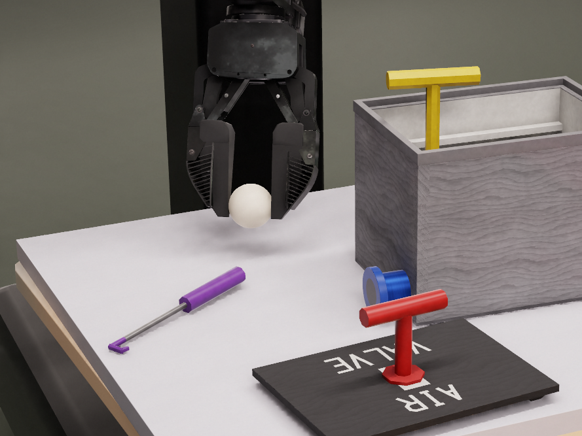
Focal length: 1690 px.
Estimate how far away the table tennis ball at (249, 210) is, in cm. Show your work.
Actual size ≈ 3.9 cm
Opposite edges: (249, 183), (249, 228)
Size in pixels = 228 − 183 = 45 px
Distance from the camera = focal length × actual size / size in pixels = 1690 × 3.9 / 45 = 146.5 cm
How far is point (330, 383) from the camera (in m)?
1.252
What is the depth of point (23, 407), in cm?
203.8
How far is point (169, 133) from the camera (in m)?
2.041
